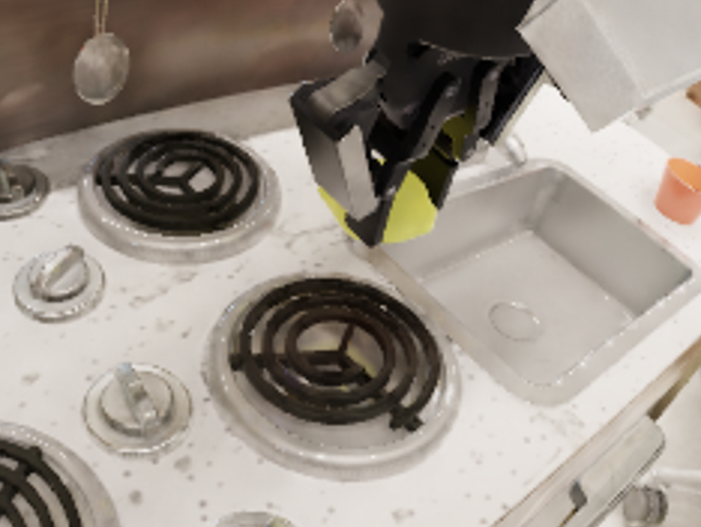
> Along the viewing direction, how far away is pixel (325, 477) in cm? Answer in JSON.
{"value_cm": 30.2}
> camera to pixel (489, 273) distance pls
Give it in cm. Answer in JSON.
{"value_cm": 55.3}
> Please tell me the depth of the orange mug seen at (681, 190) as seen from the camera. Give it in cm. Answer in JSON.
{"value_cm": 52.8}
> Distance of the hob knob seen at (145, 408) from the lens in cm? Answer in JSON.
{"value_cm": 29.1}
